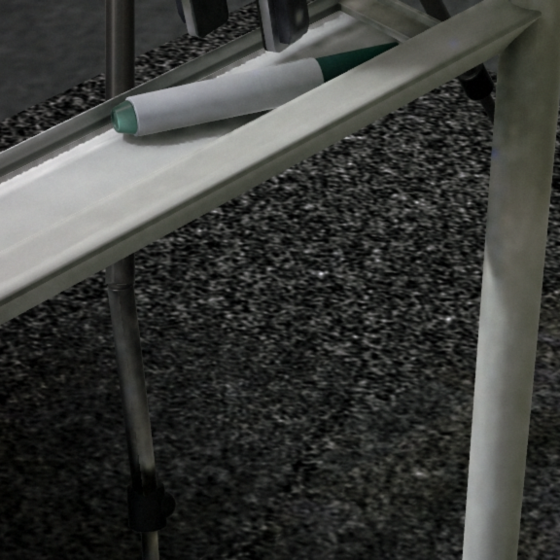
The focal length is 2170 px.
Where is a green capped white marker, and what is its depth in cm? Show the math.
Pixel: (214, 102)
Edges: (111, 122), (322, 76)
Span in the image = √((322 - 111)² + (122 - 76)²) = 216 px
Real span ≈ 9.8 cm
Distance = focal length × real span / span in the image = 2170 × 9.8 / 216 = 98.5 cm
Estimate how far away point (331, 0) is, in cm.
105.0
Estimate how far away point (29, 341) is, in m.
1.898
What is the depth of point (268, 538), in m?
1.710
